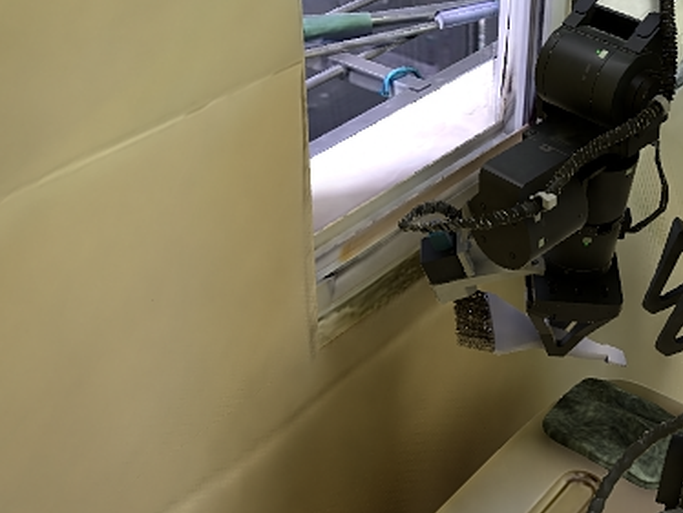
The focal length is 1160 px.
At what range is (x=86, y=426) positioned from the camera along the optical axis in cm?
78.6

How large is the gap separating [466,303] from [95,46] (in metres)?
0.372

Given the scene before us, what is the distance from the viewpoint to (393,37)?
4.756 ft

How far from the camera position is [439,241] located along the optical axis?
0.849 m

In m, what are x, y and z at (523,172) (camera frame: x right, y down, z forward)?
(0.115, -0.053, 0.728)

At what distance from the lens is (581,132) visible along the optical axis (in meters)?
0.762

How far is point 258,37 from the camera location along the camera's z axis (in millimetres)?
769

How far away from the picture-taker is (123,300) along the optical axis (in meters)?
0.768

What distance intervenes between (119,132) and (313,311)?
0.270 metres

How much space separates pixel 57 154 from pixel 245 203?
167 mm

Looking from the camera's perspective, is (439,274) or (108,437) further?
(439,274)

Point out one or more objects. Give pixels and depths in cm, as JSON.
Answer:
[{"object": "light purple squeegee", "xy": [459, 17], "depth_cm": 145.6}, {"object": "brush", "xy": [515, 329], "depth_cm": 90.5}]

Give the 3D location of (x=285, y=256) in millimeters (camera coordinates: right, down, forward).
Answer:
(-41, 0, 877)

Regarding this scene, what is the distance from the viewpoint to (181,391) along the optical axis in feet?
2.773

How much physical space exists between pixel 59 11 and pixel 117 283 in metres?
0.186

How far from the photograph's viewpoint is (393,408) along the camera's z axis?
1.082 m
